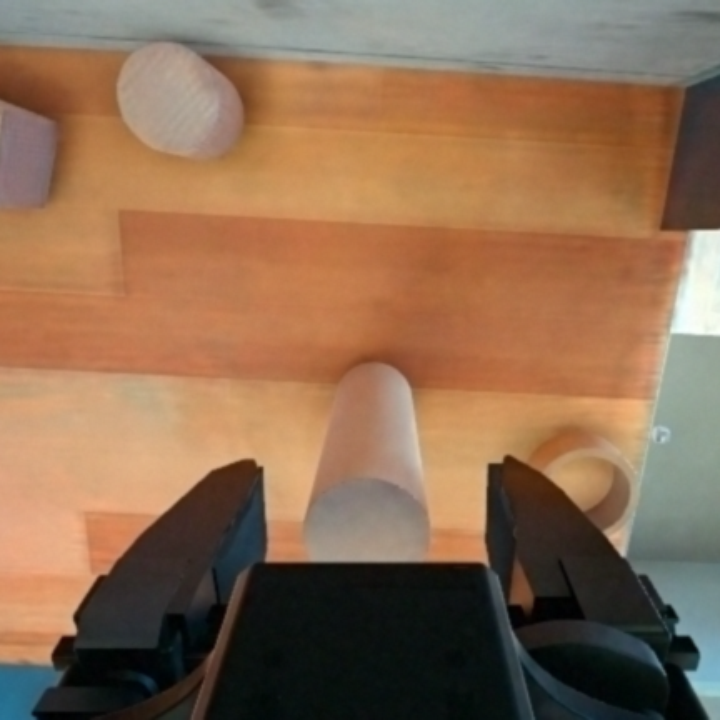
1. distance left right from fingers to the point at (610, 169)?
Right: 79 mm.
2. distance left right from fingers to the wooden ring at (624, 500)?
Right: 92 mm.
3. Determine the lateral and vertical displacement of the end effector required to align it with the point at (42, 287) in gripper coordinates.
Left: 121 mm, then up: 28 mm.
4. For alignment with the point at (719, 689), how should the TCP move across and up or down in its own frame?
Right: 154 mm, then down: 154 mm.
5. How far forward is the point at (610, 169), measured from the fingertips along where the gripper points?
88 mm.
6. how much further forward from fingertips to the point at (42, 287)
83 mm.
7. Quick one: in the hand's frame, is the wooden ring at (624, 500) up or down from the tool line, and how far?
Down: 49 mm.
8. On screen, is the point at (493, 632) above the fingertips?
No.
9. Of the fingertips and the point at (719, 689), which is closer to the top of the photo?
The fingertips.
